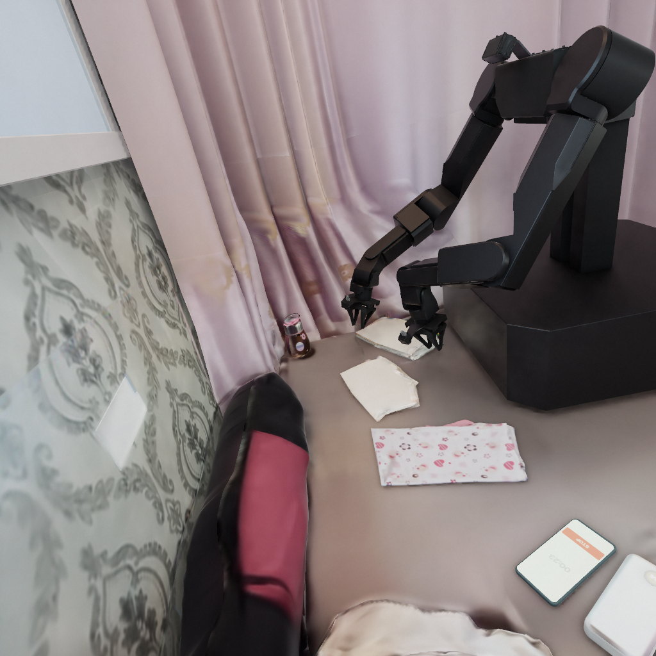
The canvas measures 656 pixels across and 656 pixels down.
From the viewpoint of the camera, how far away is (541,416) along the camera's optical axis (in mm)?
984

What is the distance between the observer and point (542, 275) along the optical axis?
3.565ft

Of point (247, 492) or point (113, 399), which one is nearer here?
point (113, 399)

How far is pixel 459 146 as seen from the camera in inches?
46.72

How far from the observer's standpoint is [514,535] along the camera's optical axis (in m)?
0.730

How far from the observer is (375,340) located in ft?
4.608

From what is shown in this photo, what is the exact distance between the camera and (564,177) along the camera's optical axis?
0.764 m

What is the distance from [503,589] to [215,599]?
1.451 ft

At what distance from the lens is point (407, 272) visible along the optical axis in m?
1.053

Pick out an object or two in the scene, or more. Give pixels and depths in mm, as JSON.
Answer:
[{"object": "folded cream garment", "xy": [382, 377], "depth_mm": 1222}, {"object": "brown bottle", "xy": [295, 346], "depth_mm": 1420}, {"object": "white paper", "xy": [132, 415], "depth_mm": 649}, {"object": "black pink bag", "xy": [259, 589], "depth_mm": 615}, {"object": "phone", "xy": [567, 552], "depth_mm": 679}]

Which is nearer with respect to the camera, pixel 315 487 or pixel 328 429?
pixel 315 487

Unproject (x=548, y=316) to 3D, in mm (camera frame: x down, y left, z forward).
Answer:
(-24, -479, 904)

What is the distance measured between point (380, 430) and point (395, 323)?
0.532 metres

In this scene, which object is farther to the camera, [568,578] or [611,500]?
[611,500]

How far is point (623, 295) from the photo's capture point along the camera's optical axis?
92.1 cm

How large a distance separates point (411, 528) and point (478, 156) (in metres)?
0.988

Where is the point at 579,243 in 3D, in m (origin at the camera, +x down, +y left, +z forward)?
(-0.210, -0.622, 1.032)

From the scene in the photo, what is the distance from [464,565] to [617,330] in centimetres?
56.5
